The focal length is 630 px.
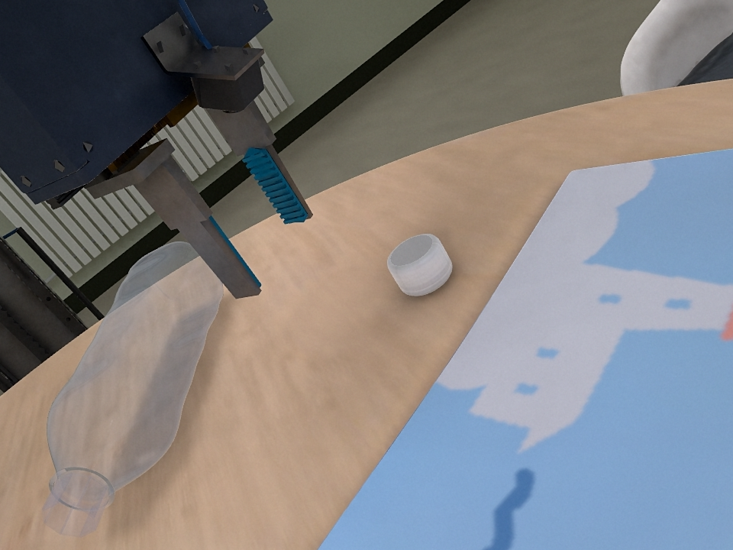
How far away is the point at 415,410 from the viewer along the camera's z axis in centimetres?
28.3

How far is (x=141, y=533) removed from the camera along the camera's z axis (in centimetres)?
31.6

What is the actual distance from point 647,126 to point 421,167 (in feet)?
0.548

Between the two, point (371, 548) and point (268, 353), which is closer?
point (371, 548)

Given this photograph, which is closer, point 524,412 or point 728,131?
point 524,412

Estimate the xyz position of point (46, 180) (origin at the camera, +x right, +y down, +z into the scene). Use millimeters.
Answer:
(-127, -37, 244)

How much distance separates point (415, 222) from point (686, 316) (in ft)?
0.676

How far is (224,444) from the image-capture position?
34.0 centimetres

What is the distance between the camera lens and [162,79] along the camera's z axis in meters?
0.272

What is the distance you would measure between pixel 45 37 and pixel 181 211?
9.4 centimetres

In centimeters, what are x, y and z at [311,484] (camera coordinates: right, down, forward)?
(-2.5, 9.5, 28.4)

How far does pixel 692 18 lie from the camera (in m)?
0.862

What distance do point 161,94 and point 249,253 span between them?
0.272 m

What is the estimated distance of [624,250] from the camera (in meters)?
0.295

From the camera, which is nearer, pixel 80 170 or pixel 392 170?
pixel 80 170

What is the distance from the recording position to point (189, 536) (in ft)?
0.973

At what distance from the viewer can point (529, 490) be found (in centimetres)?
22.4
